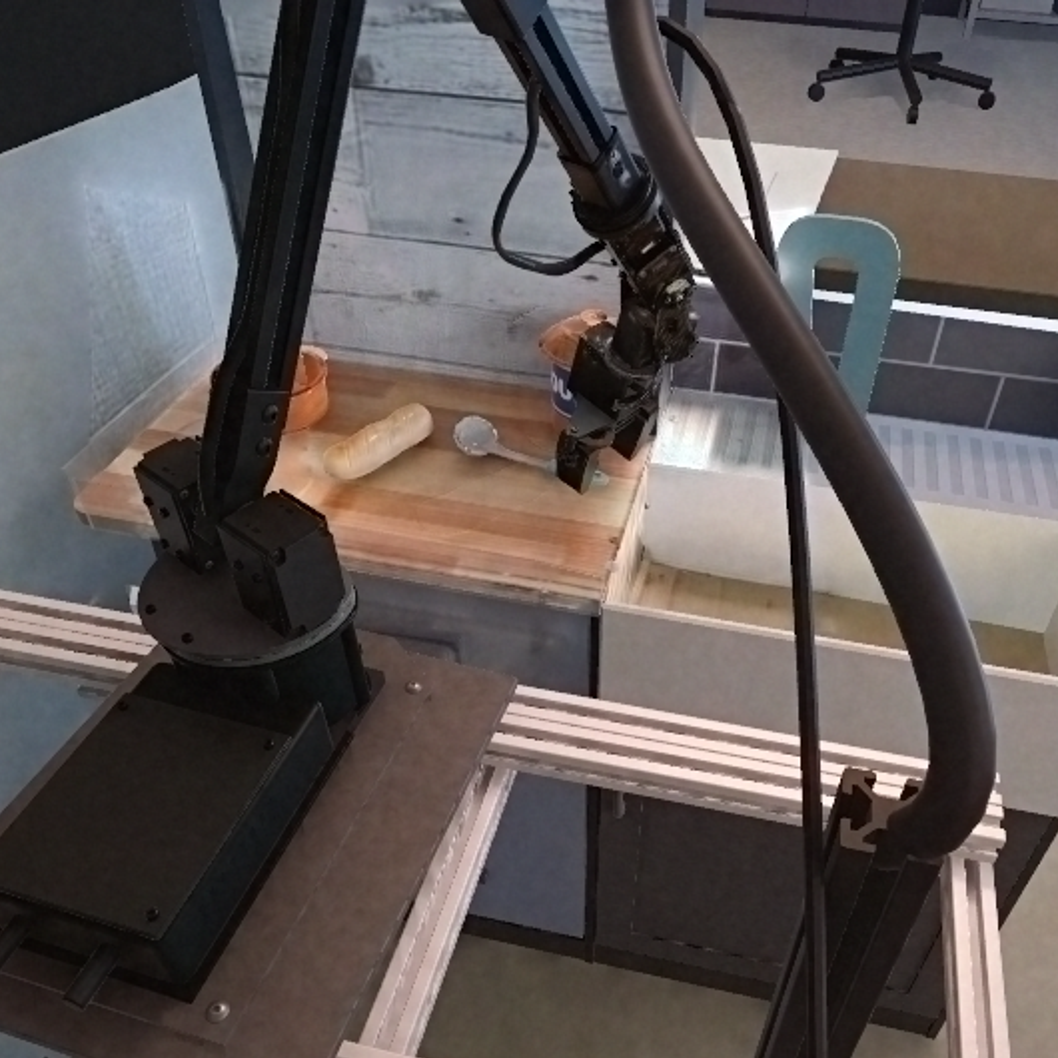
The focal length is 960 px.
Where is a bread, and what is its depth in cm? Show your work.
Position in the image: (406, 428)
Endpoints: (326, 472), (430, 414)
Apparent size = sqrt((430 - 326)^2 + (472 - 414)^2) = 119 px
True size: about 9.7 cm
Distance from the camera = focal length * true size / apparent size = 960 * 9.7 / 119 = 78.3 cm
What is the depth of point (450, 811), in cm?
43.7
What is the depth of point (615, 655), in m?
0.659
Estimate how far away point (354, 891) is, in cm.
40.5
